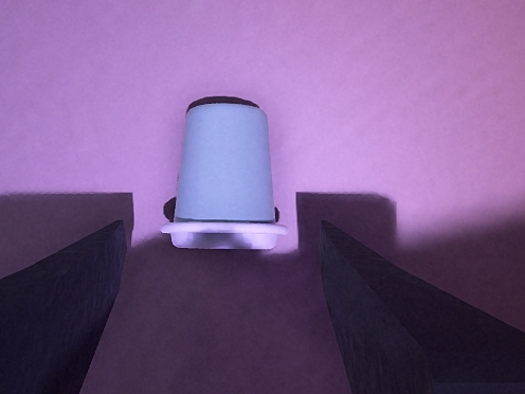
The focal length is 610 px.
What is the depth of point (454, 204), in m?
0.20
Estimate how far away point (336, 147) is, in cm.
20.0
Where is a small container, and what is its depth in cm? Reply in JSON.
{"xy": [229, 164], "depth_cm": 17.1}
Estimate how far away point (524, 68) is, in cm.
19.9
